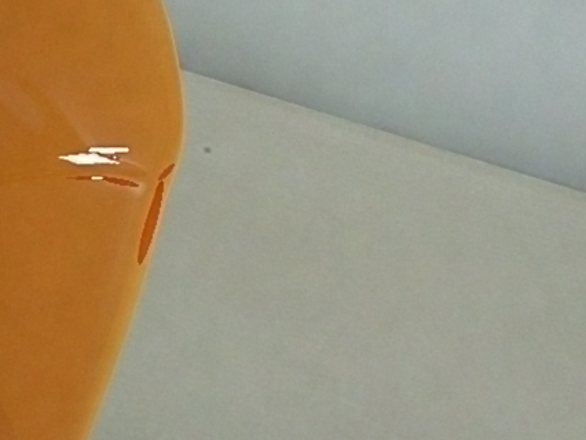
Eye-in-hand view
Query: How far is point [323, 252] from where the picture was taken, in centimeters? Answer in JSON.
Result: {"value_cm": 53.7}
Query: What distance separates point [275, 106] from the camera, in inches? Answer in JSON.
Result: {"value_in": 23.3}
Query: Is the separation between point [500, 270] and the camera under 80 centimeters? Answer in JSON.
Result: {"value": true}
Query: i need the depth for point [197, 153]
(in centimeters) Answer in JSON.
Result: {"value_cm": 55.8}
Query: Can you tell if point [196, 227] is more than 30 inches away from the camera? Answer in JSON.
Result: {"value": false}
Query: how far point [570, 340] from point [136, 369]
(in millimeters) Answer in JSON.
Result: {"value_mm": 153}
